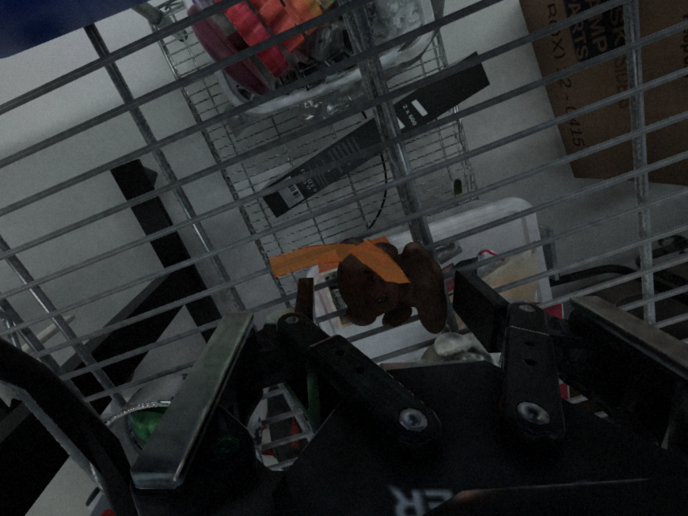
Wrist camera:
The spot at pixel 83,473 sits deeper in the scene than the spot at pixel 351,121, by 36 centimetres.
The spot at pixel 69,491 sits deeper in the scene than the spot at pixel 609,320, by 110 centimetres.
The spot at pixel 586,153 sits deeper in the scene than the spot at pixel 680,413, by 9 centimetres.
From where the picture was taken, the spot at pixel 73,341 is about 19 centimetres away.
Taking depth into account, the spot at pixel 351,121 and the spot at pixel 73,341 are 77 centimetres apart.
The straight-line distance between the spot at pixel 680,413 and the spot at pixel 83,473 is 169 centimetres.
